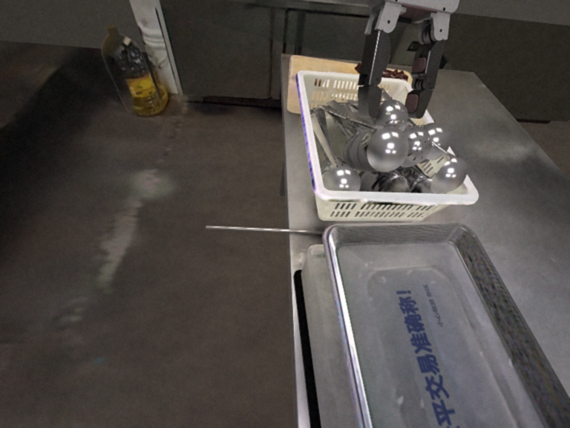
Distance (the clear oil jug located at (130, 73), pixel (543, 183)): 2.081 meters
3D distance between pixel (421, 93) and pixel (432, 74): 0.035 meters
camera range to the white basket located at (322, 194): 0.424 meters
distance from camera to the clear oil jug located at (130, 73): 1.592 meters
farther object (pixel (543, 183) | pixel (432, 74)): pixel (543, 183)
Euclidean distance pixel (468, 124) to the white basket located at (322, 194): 0.703 meters
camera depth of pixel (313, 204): 0.564 meters
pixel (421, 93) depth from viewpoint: 0.464 meters
